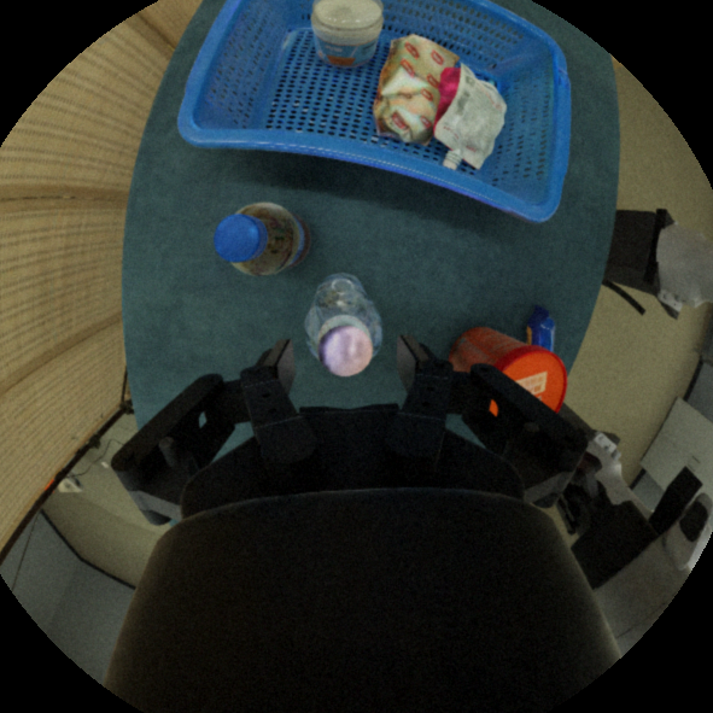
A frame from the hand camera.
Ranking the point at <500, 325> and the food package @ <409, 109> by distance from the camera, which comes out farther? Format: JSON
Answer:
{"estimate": "point at <500, 325>"}
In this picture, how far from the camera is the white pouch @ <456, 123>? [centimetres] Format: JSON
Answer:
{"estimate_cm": 20.7}
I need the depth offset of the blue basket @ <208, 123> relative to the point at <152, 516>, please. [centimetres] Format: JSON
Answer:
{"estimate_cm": 9.9}
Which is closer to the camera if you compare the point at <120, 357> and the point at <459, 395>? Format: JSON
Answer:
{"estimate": "point at <459, 395>"}
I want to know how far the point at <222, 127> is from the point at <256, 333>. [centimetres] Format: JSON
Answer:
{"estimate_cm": 24.0}
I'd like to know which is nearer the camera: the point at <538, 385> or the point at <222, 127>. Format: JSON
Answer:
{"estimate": "point at <222, 127>"}
